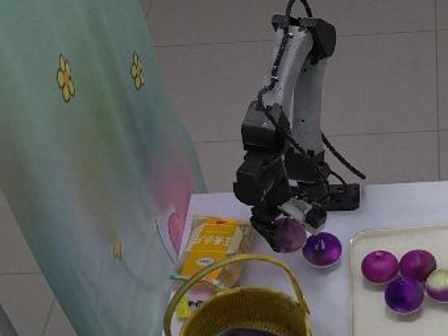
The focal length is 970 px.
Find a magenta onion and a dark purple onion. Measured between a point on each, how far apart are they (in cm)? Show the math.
Magenta onion: at (384, 264), depth ≈ 190.6 cm
Dark purple onion: at (403, 290), depth ≈ 184.7 cm
Difference in the image plane ≈ 6.2 cm
Depth difference = 190.6 - 184.7 = 5.9 cm
Distance = √(difference in the image plane² + depth difference²) = √(6.2² + 5.9²) = 8.6 cm
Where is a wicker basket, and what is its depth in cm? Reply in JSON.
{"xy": [215, 319], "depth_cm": 188.1}
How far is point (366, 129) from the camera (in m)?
3.419
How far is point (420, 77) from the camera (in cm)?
359.2
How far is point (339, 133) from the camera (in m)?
3.419
